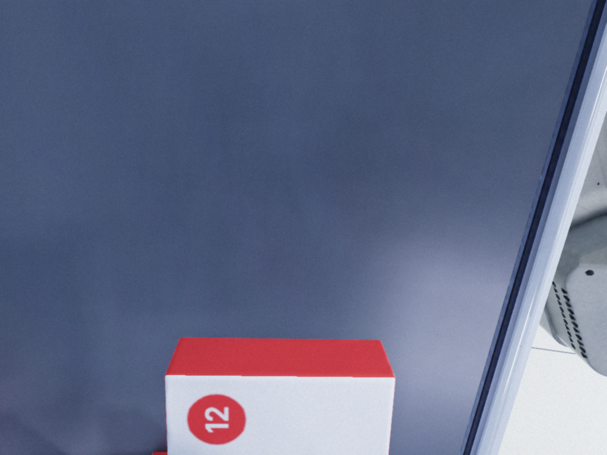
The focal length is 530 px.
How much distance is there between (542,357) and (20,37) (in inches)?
50.90

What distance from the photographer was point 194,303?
0.169m

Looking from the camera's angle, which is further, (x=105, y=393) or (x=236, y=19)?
(x=105, y=393)

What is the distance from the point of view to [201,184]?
15.9 centimetres

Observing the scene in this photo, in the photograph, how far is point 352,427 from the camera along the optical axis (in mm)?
84

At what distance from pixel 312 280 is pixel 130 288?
2.27 inches

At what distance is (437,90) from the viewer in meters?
0.154

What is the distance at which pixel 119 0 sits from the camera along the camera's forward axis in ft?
0.473

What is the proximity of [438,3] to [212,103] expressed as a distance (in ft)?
0.230

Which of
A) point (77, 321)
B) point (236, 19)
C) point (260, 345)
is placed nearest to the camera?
point (260, 345)

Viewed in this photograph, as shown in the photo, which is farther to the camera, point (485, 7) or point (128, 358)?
point (128, 358)

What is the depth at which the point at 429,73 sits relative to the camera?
153mm

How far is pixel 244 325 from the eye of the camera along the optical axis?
17.1 cm

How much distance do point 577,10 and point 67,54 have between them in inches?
5.69

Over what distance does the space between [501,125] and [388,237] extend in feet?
0.156

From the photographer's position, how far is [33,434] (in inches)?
7.05

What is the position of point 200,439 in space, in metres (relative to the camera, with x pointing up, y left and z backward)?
(-0.034, 0.016, -0.084)

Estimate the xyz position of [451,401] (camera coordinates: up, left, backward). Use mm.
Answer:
(-60, -51, -182)

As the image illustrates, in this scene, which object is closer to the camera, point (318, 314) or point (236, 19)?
point (236, 19)

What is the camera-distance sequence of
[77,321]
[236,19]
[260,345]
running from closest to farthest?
[260,345], [236,19], [77,321]

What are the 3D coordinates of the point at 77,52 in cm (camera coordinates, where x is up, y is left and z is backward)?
(4.9, 6.3, -14.7)

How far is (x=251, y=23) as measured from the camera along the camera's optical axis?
0.482 feet
